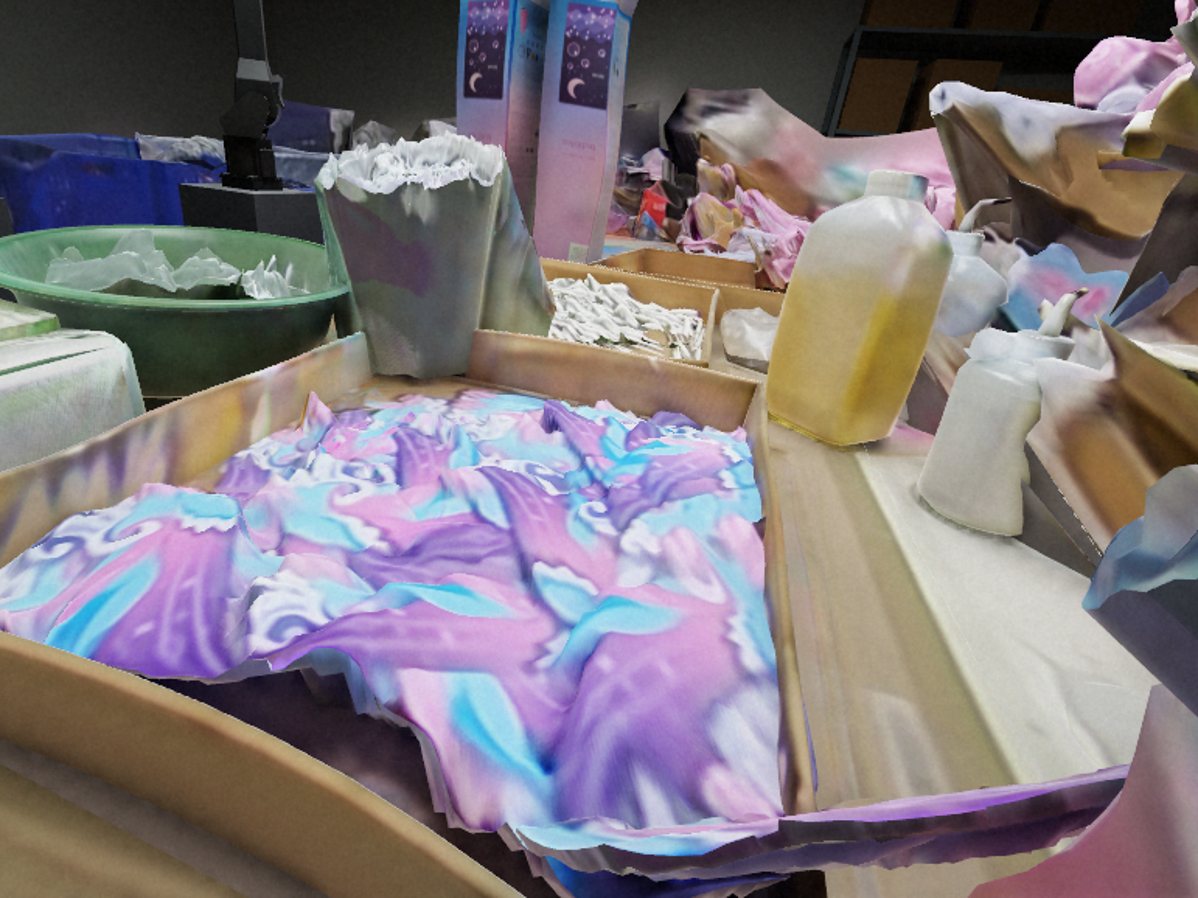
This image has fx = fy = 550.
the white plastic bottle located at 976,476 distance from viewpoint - 35.6 centimeters.
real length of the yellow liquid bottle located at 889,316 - 19.3 centimeters.
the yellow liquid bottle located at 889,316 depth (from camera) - 41.0 centimeters.
